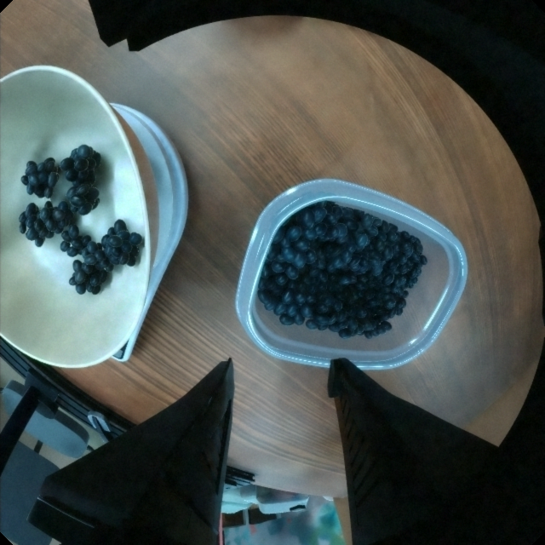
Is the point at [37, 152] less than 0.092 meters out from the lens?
no
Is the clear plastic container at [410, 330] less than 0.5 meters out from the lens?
yes
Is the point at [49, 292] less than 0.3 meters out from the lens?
yes
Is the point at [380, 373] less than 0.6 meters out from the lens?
yes
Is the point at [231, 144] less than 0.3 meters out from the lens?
yes
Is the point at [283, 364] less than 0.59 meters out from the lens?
yes
